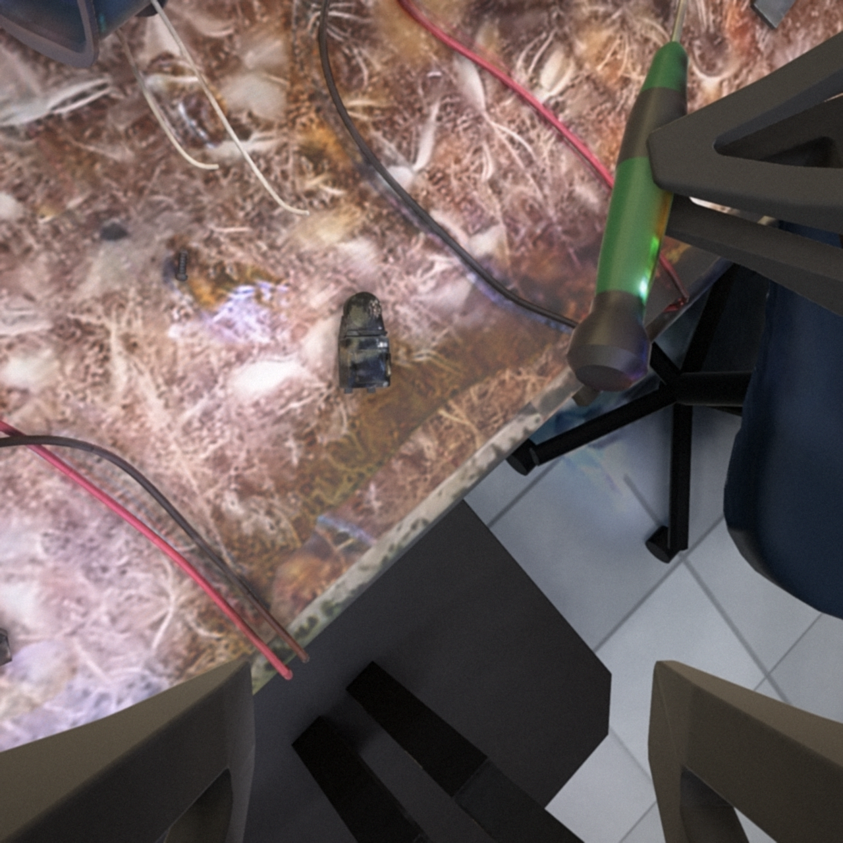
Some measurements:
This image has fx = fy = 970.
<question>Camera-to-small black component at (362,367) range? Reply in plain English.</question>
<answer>Its depth is about 16.0 in.</answer>
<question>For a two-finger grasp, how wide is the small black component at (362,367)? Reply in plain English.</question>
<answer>Approximately 0.9 in.</answer>
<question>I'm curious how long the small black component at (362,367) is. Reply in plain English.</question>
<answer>Around 1.6 in long.</answer>
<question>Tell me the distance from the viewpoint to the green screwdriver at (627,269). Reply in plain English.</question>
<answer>Looks like 9.0 in.</answer>
